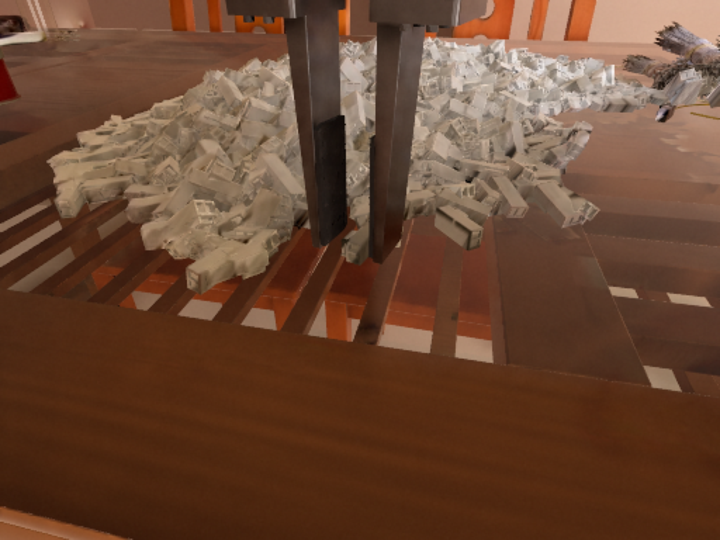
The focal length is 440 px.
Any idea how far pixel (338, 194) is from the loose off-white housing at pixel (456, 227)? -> about 6.3 cm
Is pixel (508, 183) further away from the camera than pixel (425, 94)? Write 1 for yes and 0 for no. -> 0
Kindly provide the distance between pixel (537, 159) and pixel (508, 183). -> about 5.3 cm
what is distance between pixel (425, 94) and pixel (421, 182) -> about 12.4 cm
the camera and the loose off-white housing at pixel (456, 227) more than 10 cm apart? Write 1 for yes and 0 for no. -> 1
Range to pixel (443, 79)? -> about 36.0 cm
